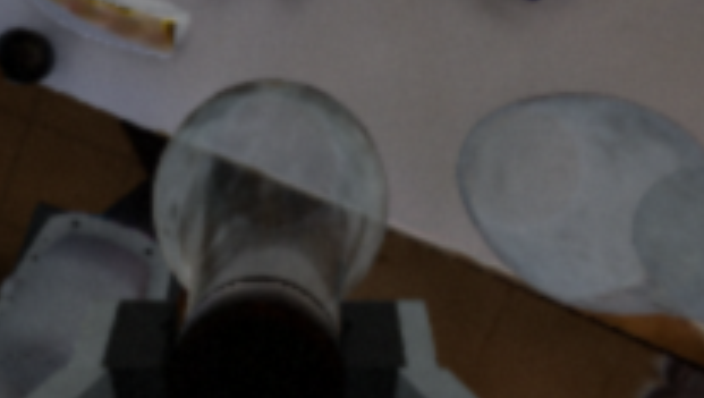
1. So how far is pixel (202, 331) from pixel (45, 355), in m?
about 0.601 m
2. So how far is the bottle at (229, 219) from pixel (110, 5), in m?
about 0.278 m
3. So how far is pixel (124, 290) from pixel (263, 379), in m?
about 0.634 m
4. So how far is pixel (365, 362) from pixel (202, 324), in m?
about 0.026 m
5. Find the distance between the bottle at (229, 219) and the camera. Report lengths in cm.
about 17.9 cm
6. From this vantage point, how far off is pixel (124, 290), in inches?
about 28.3 in
